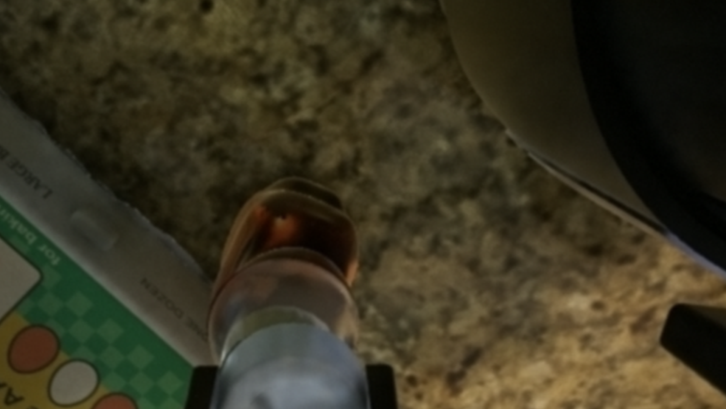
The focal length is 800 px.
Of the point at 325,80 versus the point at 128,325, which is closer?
the point at 128,325

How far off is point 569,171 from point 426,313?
17.2 centimetres

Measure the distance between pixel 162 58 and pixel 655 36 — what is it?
0.250 m

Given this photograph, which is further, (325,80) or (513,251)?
(513,251)

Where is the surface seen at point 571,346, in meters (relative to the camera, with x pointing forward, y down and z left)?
(0.389, 0.068, -0.100)

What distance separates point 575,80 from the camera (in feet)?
0.532

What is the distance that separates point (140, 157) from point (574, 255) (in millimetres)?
204

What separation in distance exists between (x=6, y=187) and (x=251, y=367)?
0.466 ft

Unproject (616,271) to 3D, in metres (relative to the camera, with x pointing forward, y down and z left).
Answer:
(0.381, 0.031, -0.118)

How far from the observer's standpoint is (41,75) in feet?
1.107

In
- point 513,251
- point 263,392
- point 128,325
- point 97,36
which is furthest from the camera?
point 513,251

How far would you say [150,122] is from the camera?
1.135ft

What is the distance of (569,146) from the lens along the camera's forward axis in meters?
0.193

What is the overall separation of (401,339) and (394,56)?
133mm

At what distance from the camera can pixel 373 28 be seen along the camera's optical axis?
0.344 meters

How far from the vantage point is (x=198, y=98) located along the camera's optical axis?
345 millimetres

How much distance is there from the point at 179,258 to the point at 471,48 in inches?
5.87

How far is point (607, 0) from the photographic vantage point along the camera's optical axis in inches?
5.76

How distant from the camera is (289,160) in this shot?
35.5cm

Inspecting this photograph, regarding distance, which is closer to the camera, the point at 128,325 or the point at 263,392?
the point at 263,392

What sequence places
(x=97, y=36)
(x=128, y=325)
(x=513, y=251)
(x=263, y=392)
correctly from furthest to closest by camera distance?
1. (x=513, y=251)
2. (x=97, y=36)
3. (x=128, y=325)
4. (x=263, y=392)

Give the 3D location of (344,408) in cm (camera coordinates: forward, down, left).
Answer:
(20.1, 5.2, 0.5)

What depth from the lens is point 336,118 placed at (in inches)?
13.87
